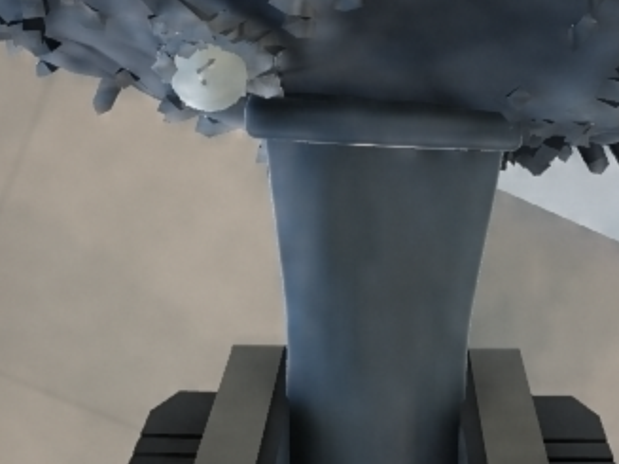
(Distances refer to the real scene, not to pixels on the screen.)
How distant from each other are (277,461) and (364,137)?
0.03 meters

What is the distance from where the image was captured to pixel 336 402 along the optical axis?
0.463ft

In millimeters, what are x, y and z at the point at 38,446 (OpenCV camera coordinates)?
(-206, 163, 1239)

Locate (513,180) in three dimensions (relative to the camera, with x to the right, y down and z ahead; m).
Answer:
(0.031, -0.008, 0.240)

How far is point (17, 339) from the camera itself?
1.21 meters

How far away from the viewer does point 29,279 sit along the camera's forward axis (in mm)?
1196

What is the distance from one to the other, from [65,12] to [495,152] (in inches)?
1.45

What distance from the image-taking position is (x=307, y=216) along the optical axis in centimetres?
13.6

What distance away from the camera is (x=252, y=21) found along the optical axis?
0.12 m

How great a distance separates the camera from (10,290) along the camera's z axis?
3.935ft

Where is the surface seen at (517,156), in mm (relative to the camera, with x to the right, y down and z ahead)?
(18, -7, 141)

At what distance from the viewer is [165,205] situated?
1.17 metres

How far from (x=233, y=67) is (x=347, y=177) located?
0.02m

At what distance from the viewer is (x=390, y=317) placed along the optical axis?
13.8 cm

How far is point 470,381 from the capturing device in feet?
0.48

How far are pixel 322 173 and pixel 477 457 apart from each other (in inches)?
1.06

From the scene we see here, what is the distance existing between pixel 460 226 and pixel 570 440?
0.079 ft

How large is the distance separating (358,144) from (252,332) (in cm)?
107.1
